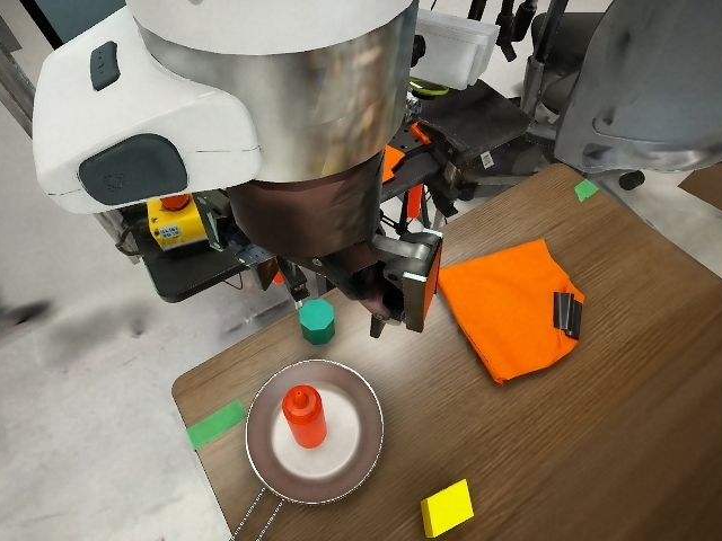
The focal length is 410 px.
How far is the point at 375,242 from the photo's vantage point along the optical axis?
0.214 metres

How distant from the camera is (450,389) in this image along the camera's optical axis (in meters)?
0.451

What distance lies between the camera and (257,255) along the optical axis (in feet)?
0.805

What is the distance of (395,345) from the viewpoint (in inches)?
18.74

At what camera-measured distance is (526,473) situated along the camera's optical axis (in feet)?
1.341

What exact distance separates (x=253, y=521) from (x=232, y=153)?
1.230 feet

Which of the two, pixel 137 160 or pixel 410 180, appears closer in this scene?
pixel 137 160

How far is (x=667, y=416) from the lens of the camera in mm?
443

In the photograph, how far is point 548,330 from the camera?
469 millimetres

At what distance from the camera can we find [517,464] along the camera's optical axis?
1.354 feet

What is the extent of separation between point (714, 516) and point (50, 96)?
0.574 metres

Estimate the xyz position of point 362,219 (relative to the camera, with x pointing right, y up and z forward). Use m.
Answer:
(0.000, 0.023, 0.184)

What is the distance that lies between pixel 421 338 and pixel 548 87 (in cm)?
88.0

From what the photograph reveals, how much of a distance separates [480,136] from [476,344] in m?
0.333

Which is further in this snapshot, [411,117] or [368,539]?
[411,117]

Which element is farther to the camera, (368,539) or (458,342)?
(458,342)

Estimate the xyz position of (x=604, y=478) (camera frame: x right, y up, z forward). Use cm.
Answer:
(23.2, -20.0, 40.9)

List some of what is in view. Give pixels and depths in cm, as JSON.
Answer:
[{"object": "green octagonal block", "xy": [315, 312], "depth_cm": 45.0}, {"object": "orange squeeze bottle", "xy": [307, 434], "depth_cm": 36.8}, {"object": "silver pan", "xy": [301, 472], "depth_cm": 39.9}, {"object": "orange folded cloth", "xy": [519, 286], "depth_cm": 50.4}, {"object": "yellow block", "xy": [454, 512], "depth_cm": 35.3}]
